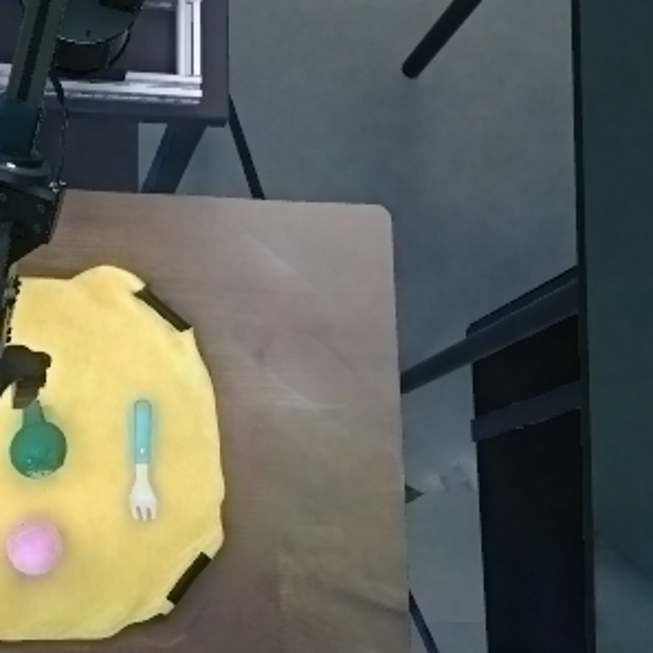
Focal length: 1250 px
point (192, 275) / the pink rounded toy near (36, 552) distance - 271 millimeters
more remote of point (311, 240) and the pink rounded toy near (36, 552) - point (311, 240)
the fork near (144, 495) range from camera - 997 millimeters
point (3, 190) or point (192, 275) farther away - point (192, 275)
camera depth of point (12, 467) - 983 millimeters
point (71, 438) camera range - 1001 millimeters
point (104, 231) camera depth - 1047 millimeters
